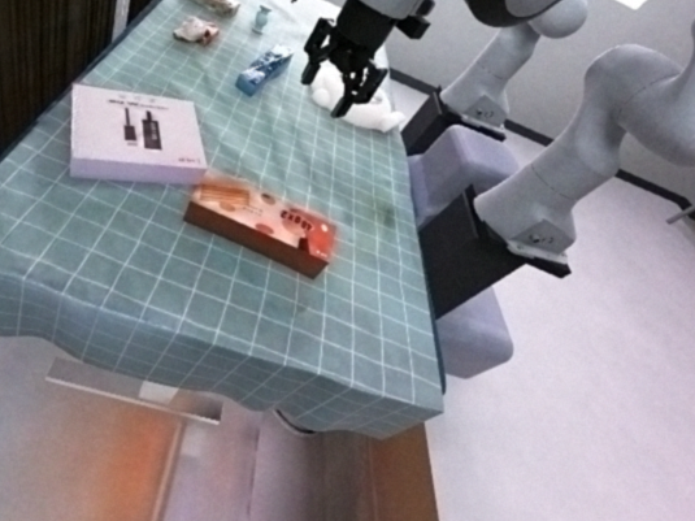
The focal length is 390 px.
What's the front-to-back distance from the orange biscuit box at (x=270, y=231) to the blue snack package at (x=282, y=56), relative to the camera?
1) 26 inches
2) 12 inches
2
Please report the distance between the lens and point (x=139, y=367).
1) 40 inches
2) 21 inches
2
Am I right that point (x=153, y=313) is closer to the camera than point (x=242, y=287), or not?
1) No
2) Yes
2
